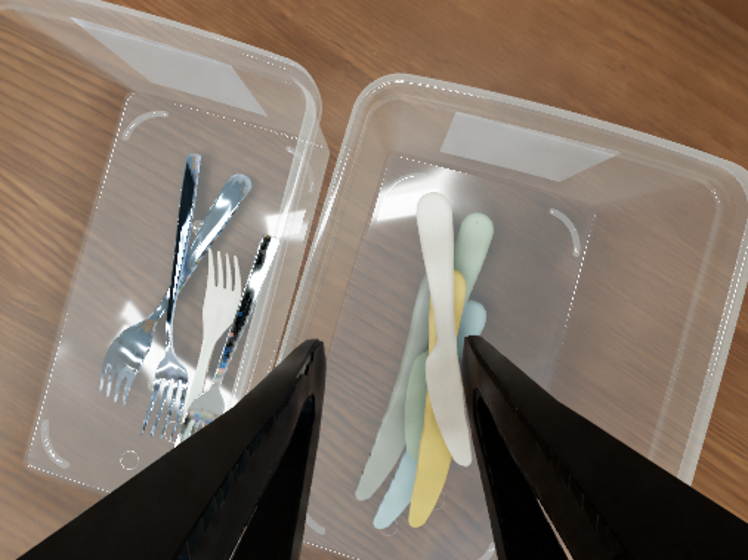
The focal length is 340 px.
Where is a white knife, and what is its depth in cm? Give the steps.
Pixel: (436, 241)
Edge pixels: (430, 192), (451, 454)
Apparent span = √((451 - 430)² + (454 - 192)²) = 263 px
Actual span ≈ 16.5 cm
Depth = focal length × actual span / apparent span = 340 × 16.5 / 263 = 21.3 cm
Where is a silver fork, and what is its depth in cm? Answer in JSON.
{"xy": [127, 349], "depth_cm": 23.2}
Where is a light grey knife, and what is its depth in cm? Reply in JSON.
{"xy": [385, 460], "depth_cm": 23.9}
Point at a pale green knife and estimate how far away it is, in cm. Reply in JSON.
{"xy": [476, 225], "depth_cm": 22.6}
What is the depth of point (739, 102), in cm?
24.4
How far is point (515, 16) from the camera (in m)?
0.247
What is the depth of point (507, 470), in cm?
7.3
